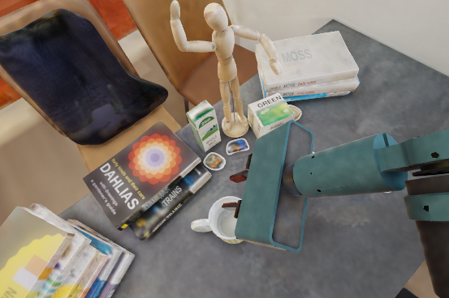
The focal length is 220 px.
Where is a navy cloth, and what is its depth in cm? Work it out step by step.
Position in the image: (52, 73)
Endpoints: (39, 107), (105, 42)
Size in pixels = sqrt((105 - 39)**2 + (107 - 42)**2) = 93 px
Actual size ~ 32.4 cm
Depth = focal length * actual size / size in pixels = 220 * 32.4 / 93 = 76.6 cm
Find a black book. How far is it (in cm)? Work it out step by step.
Position in the image: (151, 223)
Endpoints: (135, 234), (205, 167)
Size in pixels = sqrt((205 - 135)**2 + (234 - 167)**2) = 97 px
Actual size ~ 20.8 cm
Depth = focal length * actual size / size in pixels = 220 * 20.8 / 97 = 47.2 cm
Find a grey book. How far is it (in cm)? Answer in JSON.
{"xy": [110, 291], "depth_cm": 44.0}
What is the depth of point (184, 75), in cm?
104.7
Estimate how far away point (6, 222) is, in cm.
42.6
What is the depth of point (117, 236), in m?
0.504
